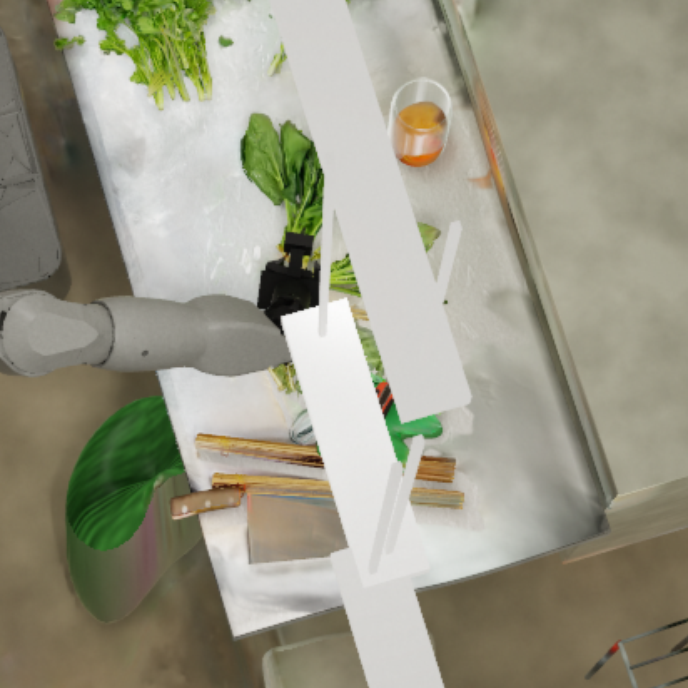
In camera coordinates, pixel <475, 288> has a depth of 3.8 m.
Along the camera's viewing axis, pixel <269, 673> is 4.1 m out.
Pixel <222, 586> has a depth from the camera of 3.6 m.
The distance from the camera to pixel <496, 421> is 3.7 m.
